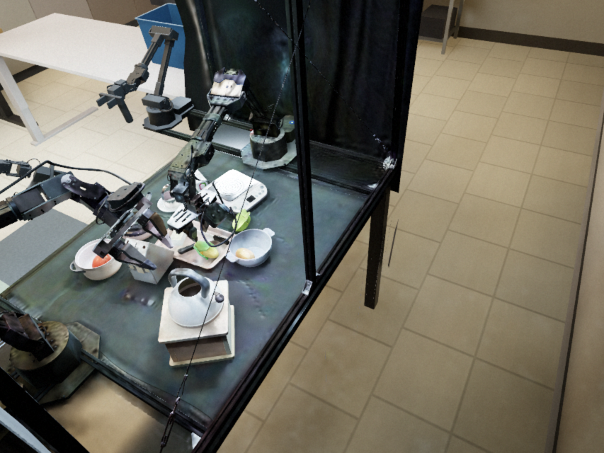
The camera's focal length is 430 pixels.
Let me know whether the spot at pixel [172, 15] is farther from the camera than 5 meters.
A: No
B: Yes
A
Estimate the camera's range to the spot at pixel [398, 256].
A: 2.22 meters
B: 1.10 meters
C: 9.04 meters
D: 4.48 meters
A
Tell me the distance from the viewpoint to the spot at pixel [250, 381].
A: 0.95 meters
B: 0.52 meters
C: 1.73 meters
A
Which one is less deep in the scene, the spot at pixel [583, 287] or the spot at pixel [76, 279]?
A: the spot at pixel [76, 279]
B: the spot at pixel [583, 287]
A
